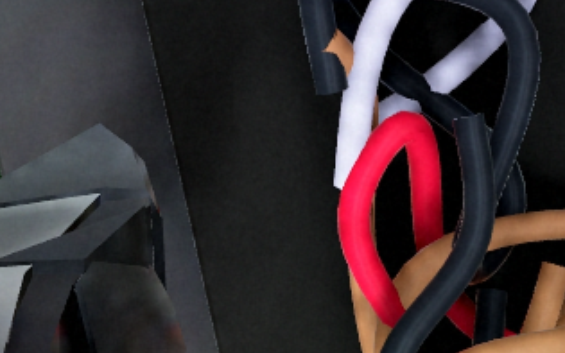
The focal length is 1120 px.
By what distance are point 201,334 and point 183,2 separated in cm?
3.5

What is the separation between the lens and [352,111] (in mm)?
85

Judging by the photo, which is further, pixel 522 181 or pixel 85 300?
pixel 522 181

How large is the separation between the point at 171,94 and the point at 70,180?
26 mm

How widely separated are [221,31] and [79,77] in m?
0.017

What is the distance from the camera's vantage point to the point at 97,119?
0.105 m

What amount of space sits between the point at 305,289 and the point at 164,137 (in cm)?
1.9

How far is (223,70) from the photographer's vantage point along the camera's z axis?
0.095 m

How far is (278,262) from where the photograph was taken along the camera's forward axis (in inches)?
3.95

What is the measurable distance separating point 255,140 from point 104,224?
3.4 cm

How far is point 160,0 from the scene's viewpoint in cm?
9.4

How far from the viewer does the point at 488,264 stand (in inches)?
3.66

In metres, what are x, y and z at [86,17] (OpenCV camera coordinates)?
(-0.017, -0.014, 0.102)

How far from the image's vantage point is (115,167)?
74 mm

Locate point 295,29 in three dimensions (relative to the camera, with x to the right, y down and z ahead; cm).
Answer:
(0.1, -1.2, 9.4)

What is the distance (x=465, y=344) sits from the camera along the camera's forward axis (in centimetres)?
10.2

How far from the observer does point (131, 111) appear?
0.344ft

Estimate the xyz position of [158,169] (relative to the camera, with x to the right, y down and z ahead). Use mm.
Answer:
(-11, -1, 106)
